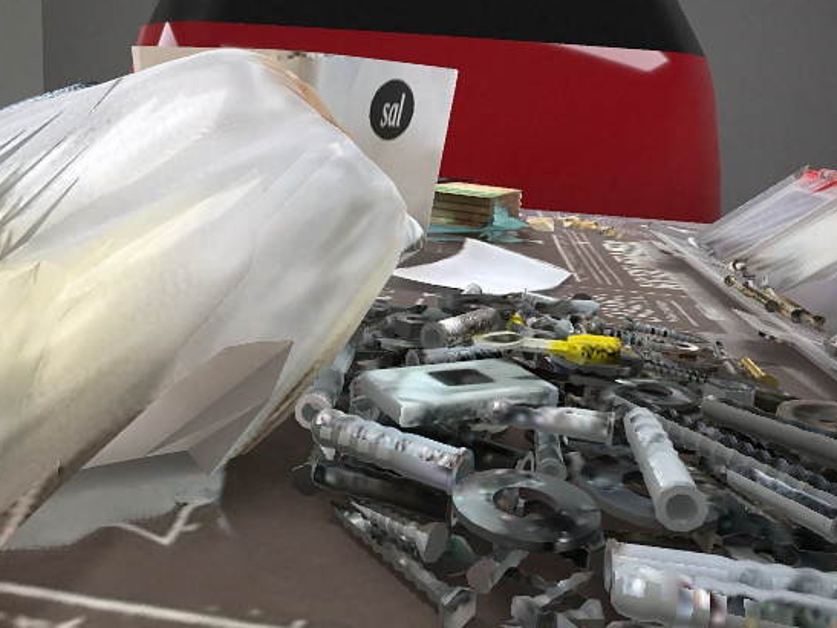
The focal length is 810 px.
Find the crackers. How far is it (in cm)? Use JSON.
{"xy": [449, 206], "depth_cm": 49.9}
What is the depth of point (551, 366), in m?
0.188
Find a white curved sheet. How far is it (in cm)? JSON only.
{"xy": [479, 261], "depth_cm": 39.8}
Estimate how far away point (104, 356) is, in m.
0.142
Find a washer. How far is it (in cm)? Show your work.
Position in the image: (586, 516)
Edge pixels: (453, 500), (601, 521)
Size in pixels = sqrt((601 - 453)^2 + (521 - 500)^2) = 149 px
Real size: about 2.4 cm
Depth = focal length * real size / size in pixels = 810 * 2.4 / 149 = 13.0 cm
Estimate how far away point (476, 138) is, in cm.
189.1
